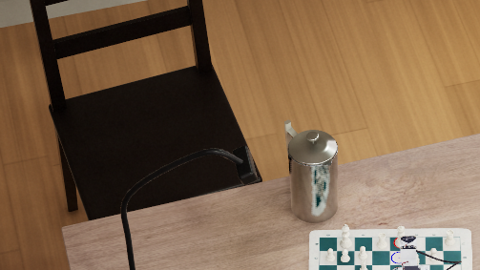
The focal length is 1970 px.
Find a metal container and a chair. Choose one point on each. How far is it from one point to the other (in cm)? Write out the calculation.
Metal container: at (306, 198), depth ~ 426.6 cm
Chair: at (120, 153), depth ~ 483.5 cm
Gap in the image plane ~ 48.8 cm
Depth gap = 483.5 - 426.6 = 56.9 cm
Straight-line distance = sqrt(gap in the image plane**2 + depth gap**2) = sqrt(48.8**2 + 56.9**2) = 75.0 cm
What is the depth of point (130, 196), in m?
3.79
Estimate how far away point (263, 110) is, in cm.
554.8
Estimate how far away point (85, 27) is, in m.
5.76
